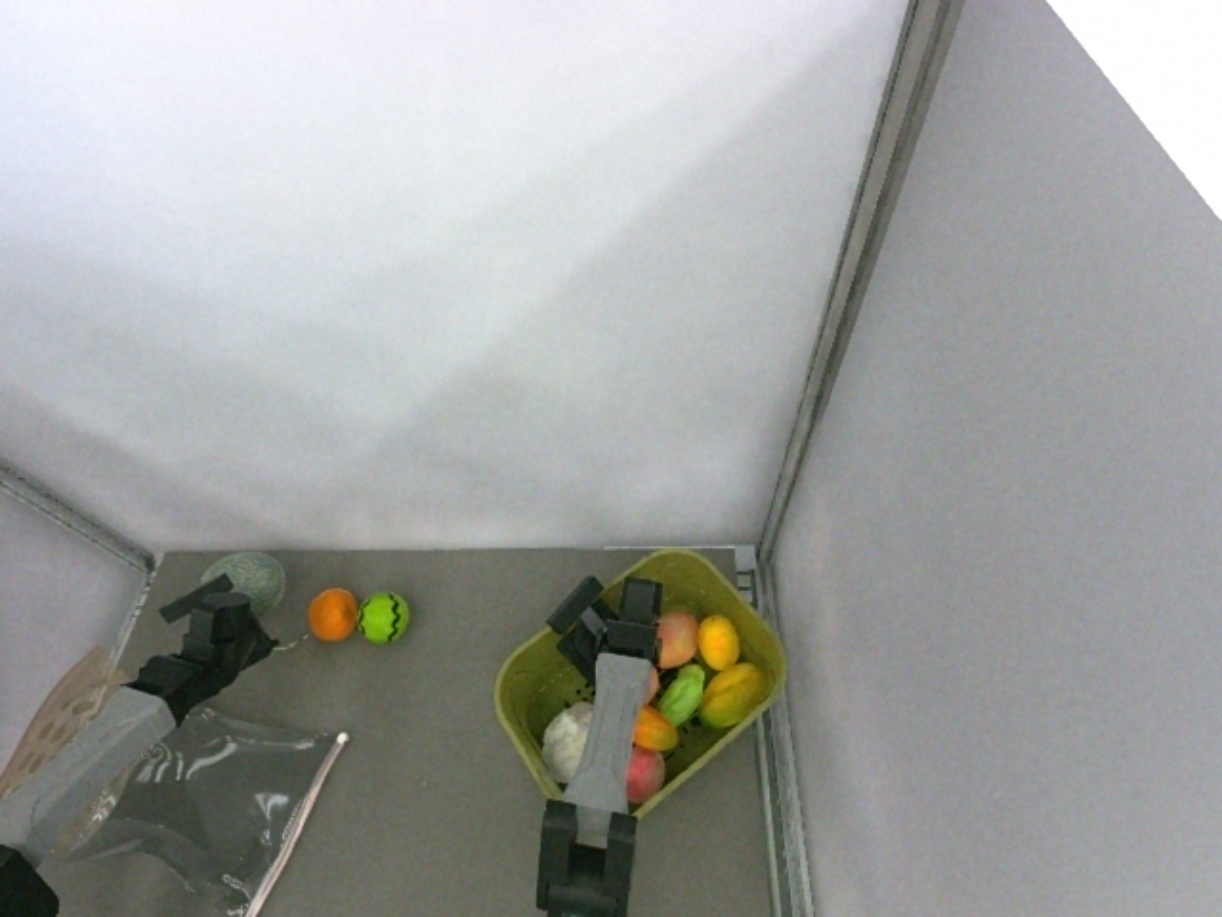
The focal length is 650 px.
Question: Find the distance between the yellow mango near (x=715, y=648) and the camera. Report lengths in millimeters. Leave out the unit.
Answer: 1003

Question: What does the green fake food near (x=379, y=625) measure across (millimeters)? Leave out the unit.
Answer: 81

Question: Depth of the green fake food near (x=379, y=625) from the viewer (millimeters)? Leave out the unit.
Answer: 1082

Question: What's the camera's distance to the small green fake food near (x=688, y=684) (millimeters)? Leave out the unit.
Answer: 986

